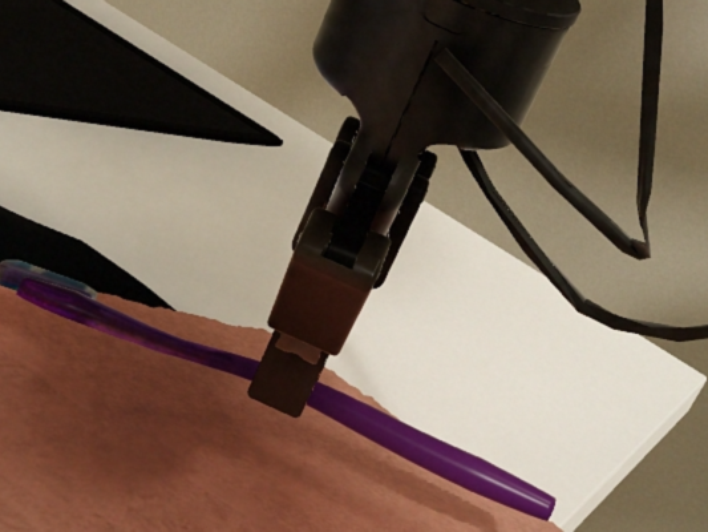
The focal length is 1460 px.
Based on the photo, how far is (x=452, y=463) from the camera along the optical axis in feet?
1.751

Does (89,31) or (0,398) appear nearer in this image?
(0,398)

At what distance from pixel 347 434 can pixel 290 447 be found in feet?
0.108

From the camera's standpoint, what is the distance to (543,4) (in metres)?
0.455

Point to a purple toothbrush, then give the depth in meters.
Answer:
(525, 498), 0.533 meters

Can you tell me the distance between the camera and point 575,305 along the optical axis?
1.532ft

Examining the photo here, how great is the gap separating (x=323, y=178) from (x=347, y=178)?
28 mm

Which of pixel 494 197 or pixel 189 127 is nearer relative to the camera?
pixel 494 197

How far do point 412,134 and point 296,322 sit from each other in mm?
75

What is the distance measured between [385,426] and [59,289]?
0.424ft

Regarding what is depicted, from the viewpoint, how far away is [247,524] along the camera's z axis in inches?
20.55

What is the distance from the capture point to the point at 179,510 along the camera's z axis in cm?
51.5

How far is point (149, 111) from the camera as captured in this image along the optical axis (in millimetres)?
790

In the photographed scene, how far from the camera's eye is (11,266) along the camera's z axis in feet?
1.737

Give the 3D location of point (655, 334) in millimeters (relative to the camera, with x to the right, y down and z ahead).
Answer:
(88, 20, 427)

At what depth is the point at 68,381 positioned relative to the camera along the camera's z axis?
0.555 meters

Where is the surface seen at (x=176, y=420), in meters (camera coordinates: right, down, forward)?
(-0.068, 0.059, 0.560)

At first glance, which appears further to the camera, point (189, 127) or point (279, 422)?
point (189, 127)
